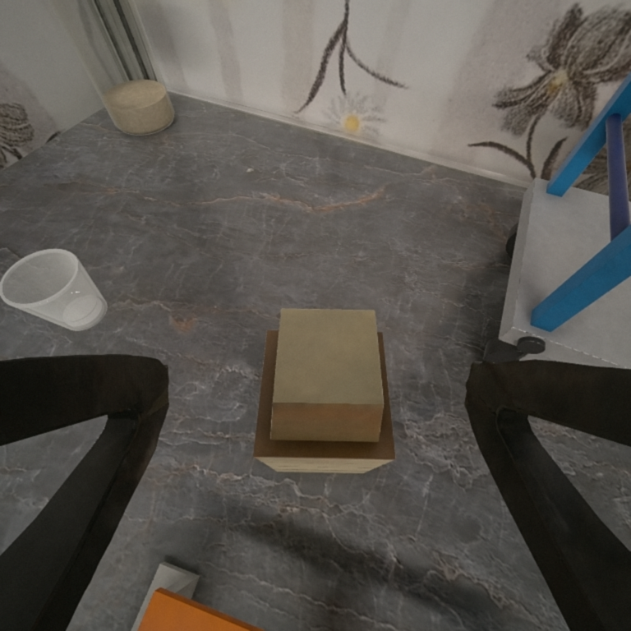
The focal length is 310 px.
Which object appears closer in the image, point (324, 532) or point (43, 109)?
point (324, 532)

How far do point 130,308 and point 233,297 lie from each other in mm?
77

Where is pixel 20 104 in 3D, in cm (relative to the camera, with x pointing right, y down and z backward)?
(-33.3, -23.8, -34.5)

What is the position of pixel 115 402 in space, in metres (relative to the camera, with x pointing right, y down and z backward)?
(-0.037, 0.016, -0.057)

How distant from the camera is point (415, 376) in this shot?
20.5 centimetres

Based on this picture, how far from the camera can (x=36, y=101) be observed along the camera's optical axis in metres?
0.36

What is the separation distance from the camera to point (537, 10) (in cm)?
24.9

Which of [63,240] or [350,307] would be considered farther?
[63,240]

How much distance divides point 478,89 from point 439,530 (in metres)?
0.38

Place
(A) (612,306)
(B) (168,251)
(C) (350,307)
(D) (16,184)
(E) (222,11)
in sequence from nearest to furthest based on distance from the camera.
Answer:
(A) (612,306) → (C) (350,307) → (B) (168,251) → (D) (16,184) → (E) (222,11)

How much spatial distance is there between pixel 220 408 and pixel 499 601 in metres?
0.17

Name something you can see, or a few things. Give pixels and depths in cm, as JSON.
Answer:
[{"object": "clear round container", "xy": [100, 48], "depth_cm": 27.8}, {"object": "translucent container", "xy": [70, 289], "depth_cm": 18.8}]

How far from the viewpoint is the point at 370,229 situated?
0.27m

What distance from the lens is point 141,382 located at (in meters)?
0.07

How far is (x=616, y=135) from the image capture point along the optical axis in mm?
152

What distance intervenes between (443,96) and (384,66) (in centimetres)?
6.8

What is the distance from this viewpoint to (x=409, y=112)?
0.34 metres

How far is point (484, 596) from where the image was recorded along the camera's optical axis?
0.15 m
